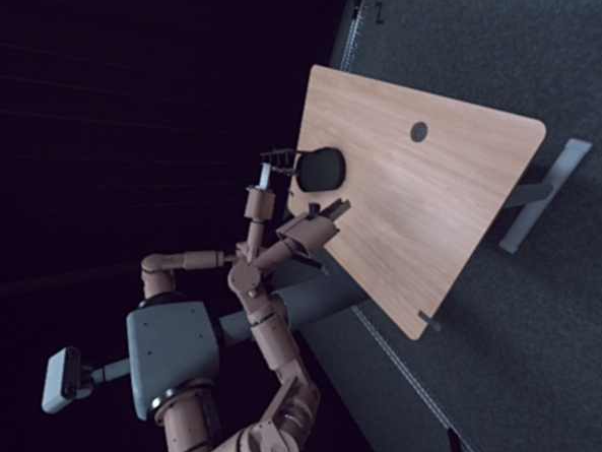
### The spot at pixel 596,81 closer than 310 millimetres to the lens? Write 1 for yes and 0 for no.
0

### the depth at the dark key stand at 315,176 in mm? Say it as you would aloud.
one thousand sixteen millimetres

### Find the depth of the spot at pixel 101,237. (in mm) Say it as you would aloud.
two thousand ninety-six millimetres

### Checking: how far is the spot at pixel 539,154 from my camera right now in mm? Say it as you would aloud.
eight hundred fifty-nine millimetres

